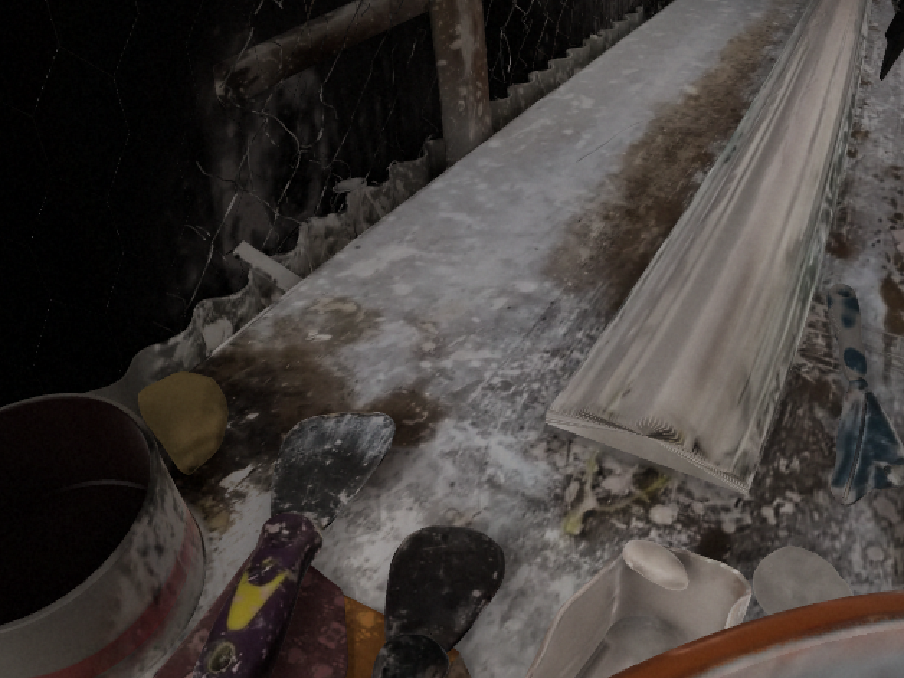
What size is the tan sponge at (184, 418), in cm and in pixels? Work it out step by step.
Physical size ~ 5.3 cm
Opposite edges: (157, 438), (223, 391)
Apparent size = sqrt((223 - 157)**2 + (438 - 391)**2) = 81 px
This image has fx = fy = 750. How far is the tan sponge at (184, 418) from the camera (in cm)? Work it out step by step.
Depth = focal length * physical size / apparent size = 750 * 5.3 / 81 = 49.1 cm
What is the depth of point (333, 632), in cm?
35.4
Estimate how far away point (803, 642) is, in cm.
13.5
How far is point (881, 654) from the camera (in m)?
0.135
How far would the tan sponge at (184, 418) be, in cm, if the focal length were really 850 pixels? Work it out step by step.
Depth = focal length * physical size / apparent size = 850 * 5.3 / 81 = 55.6 cm
